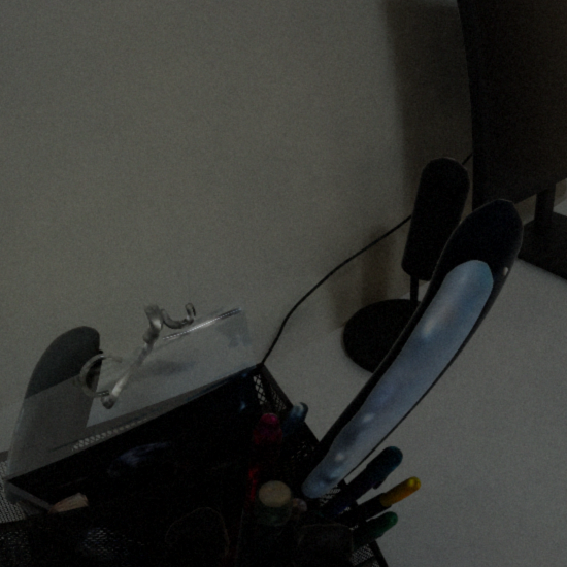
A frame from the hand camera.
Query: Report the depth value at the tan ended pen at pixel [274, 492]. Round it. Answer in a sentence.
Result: I'd estimate 0.09m.
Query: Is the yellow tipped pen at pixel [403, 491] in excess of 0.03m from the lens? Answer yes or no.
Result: yes
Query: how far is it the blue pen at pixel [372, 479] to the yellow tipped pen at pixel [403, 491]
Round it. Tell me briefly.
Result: Around 0.01m, point to point.
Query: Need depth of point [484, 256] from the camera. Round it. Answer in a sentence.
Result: That's 0.06m.
